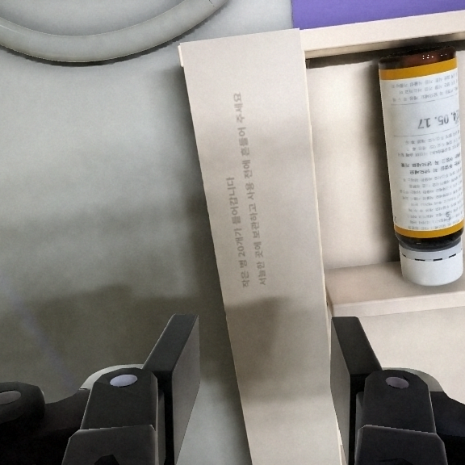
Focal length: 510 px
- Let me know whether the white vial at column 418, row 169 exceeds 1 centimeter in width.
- Yep.
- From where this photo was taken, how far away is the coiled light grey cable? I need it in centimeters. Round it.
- 16 centimeters.
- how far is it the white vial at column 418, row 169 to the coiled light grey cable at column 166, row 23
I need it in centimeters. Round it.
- 9 centimeters.
